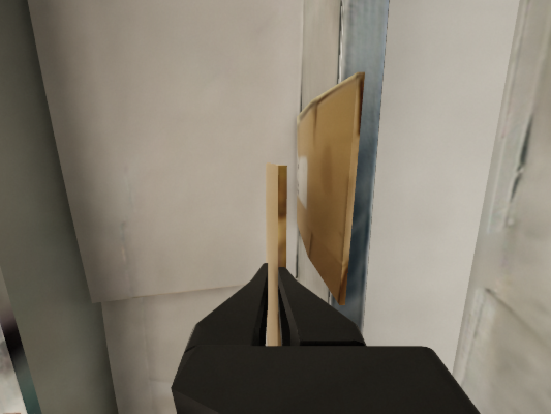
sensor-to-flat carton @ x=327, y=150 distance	19.6 centimetres
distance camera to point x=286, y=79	35.0 centimetres
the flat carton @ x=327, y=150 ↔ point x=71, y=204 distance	40.4 centimetres
